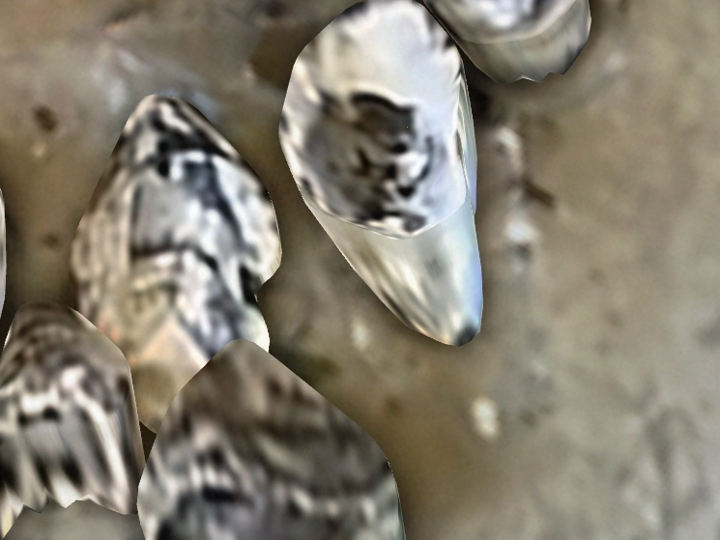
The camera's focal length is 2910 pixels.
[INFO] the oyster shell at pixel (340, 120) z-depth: 60.8 centimeters
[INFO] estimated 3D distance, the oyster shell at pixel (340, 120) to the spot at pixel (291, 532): 8.9 centimeters
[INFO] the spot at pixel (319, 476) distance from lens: 57.7 centimeters
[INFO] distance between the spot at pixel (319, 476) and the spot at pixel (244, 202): 6.6 centimeters
